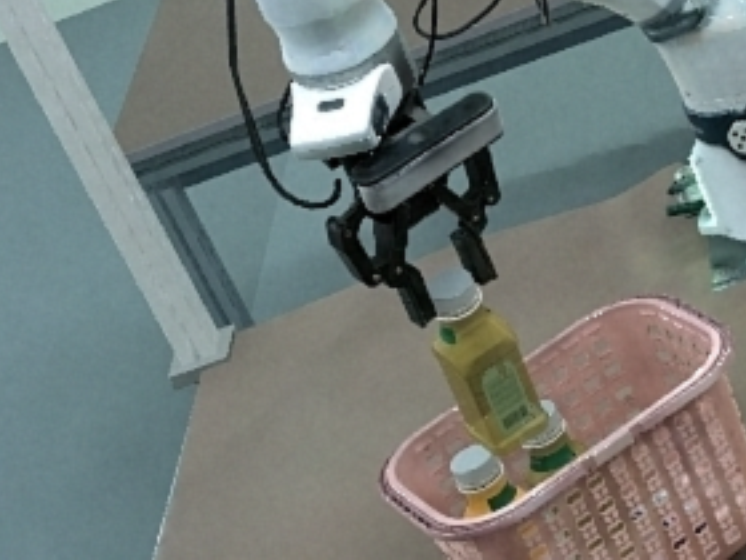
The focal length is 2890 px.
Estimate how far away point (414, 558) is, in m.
2.580
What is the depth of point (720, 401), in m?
2.342
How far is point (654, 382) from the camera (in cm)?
249.1
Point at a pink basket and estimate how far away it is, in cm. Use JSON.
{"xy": [654, 452], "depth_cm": 231.3}
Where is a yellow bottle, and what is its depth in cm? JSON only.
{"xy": [486, 340], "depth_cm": 224.8}
